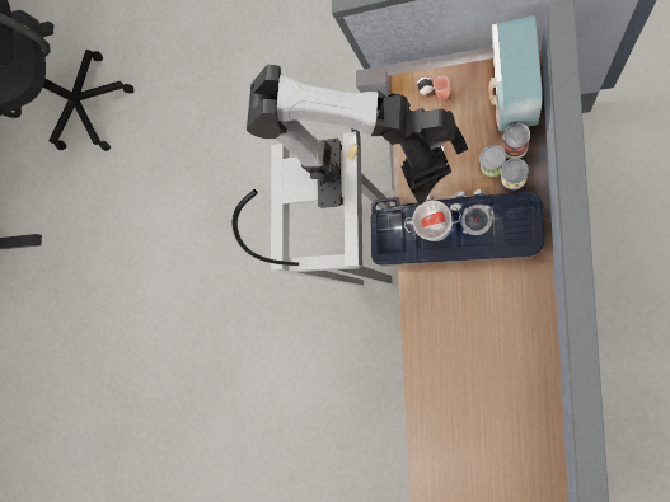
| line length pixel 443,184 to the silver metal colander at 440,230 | 15.0 centimetres |
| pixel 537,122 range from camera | 95.4 centimetres |
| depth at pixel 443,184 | 107.0 centimetres |
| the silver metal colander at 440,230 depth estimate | 99.4 centimetres |
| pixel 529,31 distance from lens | 88.9 centimetres |
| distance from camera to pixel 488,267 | 99.0 centimetres |
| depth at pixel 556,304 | 91.3 centimetres |
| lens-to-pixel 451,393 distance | 98.0 centimetres |
